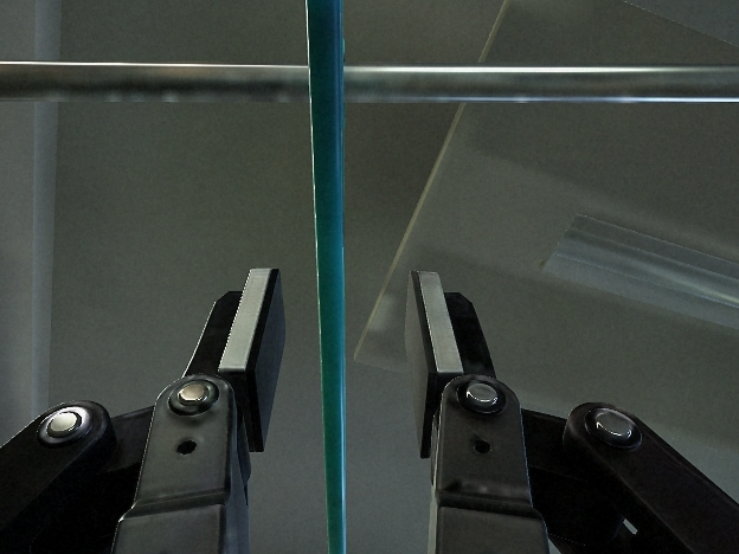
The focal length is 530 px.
Q: Verify: the clothes rack at x=621, y=79 has smaller depth from the camera than the teal hanger at x=332, y=109. (yes/no)
A: no
Q: Please estimate how far the spot at pixel x=590, y=494 lies from the clothes rack at x=621, y=79. Measure in cm.
A: 33.1 centimeters
Q: Does the spot at pixel x=378, y=96 lie beyond 20 centimeters of the camera? (yes/no)
A: yes
Q: Checking: how far is the spot at pixel x=339, y=324 from my camera right now, in cm?
A: 18.7 centimeters
Q: Tell me the distance between the spot at pixel x=327, y=213 and the teal hanger at x=332, y=109. Measure in cm.
A: 3.2 centimeters
